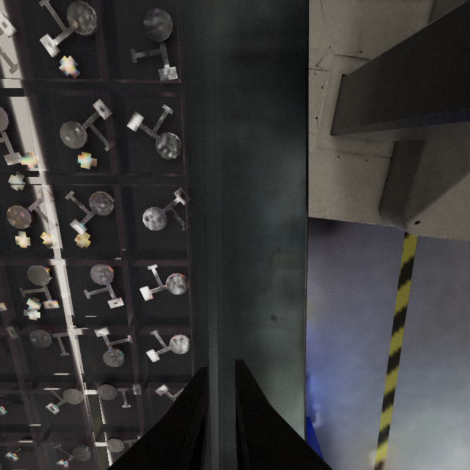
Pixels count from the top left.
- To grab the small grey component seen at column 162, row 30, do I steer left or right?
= left
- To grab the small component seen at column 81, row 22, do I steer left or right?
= left
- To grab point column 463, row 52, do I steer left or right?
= right
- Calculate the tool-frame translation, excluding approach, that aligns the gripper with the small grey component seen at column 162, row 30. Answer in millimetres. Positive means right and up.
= -26, 131
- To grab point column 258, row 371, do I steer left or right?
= right
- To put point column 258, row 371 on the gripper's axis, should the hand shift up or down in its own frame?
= down
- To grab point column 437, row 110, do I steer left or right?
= right
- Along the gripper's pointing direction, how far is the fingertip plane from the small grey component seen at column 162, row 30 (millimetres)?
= 60
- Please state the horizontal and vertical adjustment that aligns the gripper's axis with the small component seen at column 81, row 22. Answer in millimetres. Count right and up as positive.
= -61, 134
